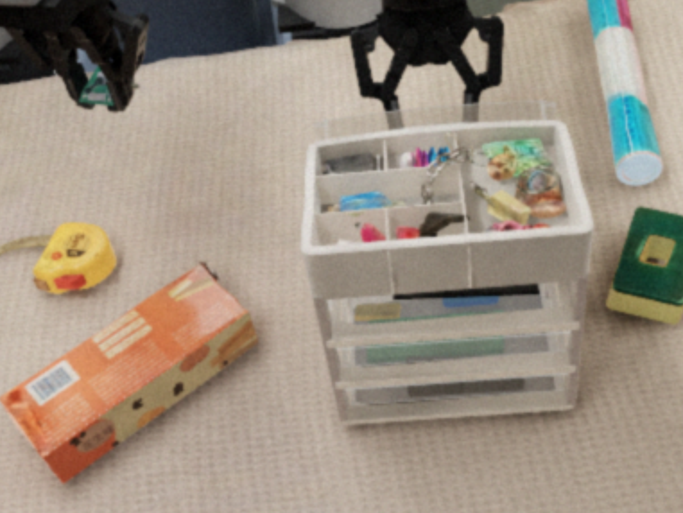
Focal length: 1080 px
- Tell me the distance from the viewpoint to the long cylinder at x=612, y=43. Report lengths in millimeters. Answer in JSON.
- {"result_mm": 1201}
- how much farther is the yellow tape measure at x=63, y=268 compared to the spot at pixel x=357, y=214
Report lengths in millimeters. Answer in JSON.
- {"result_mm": 252}
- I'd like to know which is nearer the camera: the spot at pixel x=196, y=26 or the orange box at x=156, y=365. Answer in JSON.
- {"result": "orange box at x=156, y=365"}
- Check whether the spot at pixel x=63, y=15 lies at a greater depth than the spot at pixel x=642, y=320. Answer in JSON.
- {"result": false}
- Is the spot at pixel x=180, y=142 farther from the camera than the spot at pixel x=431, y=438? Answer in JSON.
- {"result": true}
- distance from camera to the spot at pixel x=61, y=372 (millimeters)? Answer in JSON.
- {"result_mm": 987}
